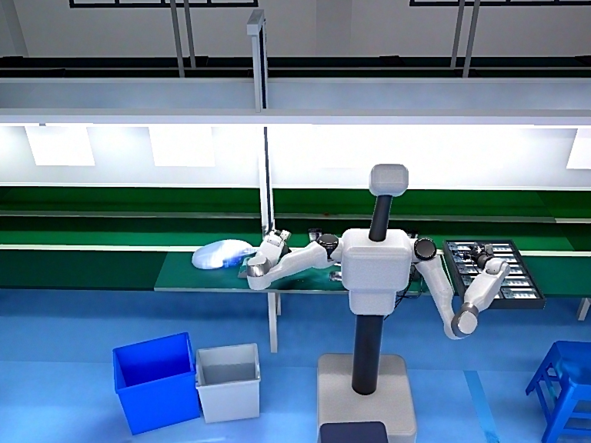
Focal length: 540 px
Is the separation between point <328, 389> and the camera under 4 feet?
No

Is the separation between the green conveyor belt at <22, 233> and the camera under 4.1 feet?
No

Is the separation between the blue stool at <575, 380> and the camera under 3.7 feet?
No

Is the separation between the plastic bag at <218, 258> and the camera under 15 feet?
Yes

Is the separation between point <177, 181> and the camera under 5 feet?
No

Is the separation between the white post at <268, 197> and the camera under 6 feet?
No

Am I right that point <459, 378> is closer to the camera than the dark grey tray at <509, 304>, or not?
No

